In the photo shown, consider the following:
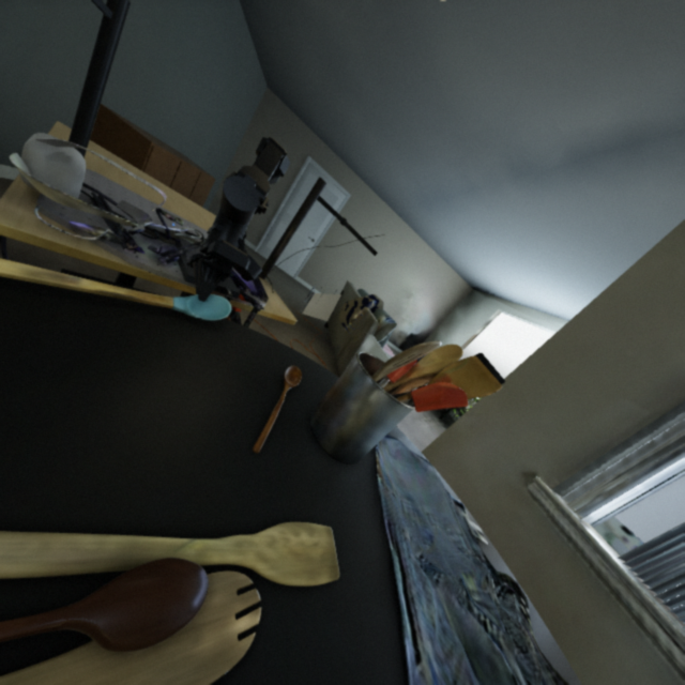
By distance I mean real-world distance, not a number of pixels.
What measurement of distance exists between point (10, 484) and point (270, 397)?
27.3 centimetres

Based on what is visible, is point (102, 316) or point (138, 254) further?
point (138, 254)

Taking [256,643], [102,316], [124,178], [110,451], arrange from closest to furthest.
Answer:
[256,643]
[110,451]
[102,316]
[124,178]

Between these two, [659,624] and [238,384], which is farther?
[659,624]

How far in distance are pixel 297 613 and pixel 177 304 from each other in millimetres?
446

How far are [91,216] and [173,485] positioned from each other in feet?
2.264

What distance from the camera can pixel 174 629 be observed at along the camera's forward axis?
0.154 metres

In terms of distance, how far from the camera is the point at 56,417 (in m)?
0.211

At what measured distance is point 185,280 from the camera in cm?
57.8

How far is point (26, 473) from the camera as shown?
17.5 centimetres

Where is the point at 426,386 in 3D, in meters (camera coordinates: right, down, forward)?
(0.143, 0.075, 0.388)

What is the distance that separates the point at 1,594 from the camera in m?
0.135

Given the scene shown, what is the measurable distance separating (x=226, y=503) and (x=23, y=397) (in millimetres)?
209

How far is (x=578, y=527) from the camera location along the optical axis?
0.602 metres

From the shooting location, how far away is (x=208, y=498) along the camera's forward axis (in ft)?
0.776

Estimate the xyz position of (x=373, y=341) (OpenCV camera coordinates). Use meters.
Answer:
(0.286, -0.005, 2.144)

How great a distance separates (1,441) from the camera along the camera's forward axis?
18.0cm
